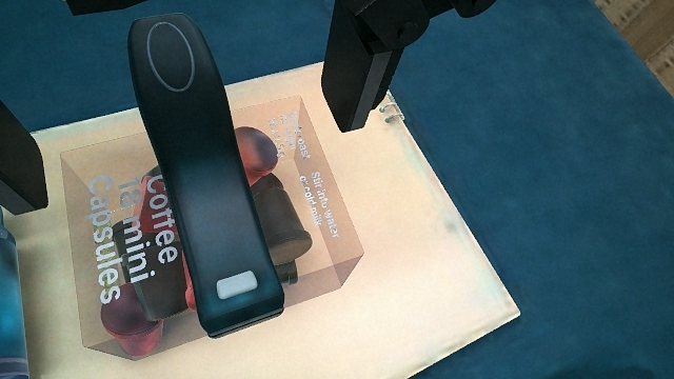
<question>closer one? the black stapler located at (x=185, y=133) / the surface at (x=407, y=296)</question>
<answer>the black stapler located at (x=185, y=133)</answer>
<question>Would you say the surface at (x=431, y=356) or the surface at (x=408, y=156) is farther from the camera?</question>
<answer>the surface at (x=408, y=156)</answer>
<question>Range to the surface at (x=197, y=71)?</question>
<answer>about 15.1 centimetres</answer>
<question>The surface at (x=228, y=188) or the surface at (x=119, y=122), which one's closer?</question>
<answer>the surface at (x=228, y=188)</answer>
